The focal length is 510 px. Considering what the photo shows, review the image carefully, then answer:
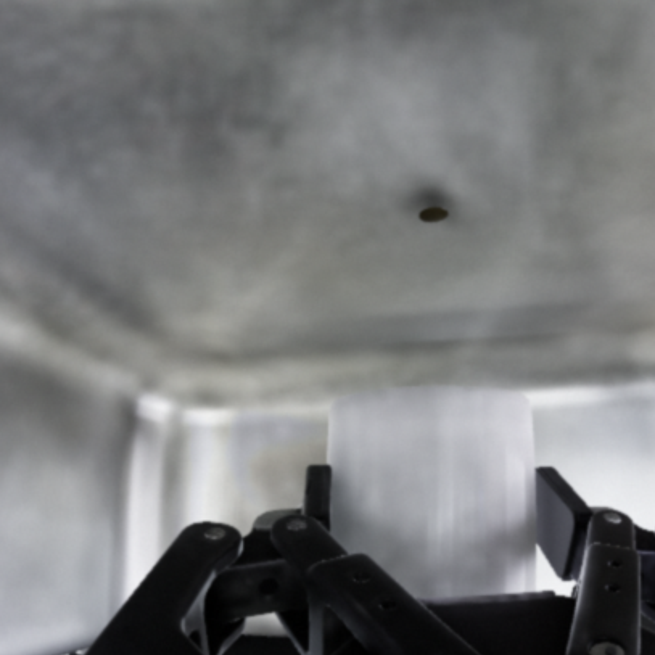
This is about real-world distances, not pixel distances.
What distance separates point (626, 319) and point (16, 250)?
0.234m

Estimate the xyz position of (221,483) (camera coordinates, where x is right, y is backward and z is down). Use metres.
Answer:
(-0.054, -0.249, 0.079)

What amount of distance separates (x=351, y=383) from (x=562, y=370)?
10.5cm

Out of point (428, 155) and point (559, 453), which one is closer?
point (428, 155)

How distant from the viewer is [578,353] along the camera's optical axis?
0.226 m

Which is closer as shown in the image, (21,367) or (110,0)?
(110,0)

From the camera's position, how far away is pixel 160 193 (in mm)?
126

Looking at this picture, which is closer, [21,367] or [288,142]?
[288,142]

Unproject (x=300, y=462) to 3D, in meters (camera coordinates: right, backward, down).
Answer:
(-0.014, -0.247, 0.067)

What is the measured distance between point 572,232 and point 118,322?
16.6 cm

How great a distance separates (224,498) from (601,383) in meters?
0.200

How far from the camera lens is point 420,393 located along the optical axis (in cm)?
13.4

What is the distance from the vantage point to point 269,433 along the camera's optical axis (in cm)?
25.4

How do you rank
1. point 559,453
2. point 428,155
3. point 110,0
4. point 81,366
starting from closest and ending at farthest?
1. point 110,0
2. point 428,155
3. point 81,366
4. point 559,453

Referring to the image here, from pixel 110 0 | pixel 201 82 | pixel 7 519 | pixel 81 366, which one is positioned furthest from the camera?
pixel 81 366

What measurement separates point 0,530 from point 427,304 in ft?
0.568

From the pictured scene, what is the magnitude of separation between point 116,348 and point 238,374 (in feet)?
0.218

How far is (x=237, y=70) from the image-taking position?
0.303ft

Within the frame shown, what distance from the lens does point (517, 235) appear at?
145 mm

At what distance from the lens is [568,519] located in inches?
4.75

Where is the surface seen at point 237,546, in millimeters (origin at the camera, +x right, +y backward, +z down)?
(-20, -102, 47)

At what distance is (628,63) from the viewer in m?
0.083

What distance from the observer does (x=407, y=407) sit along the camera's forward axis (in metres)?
0.134
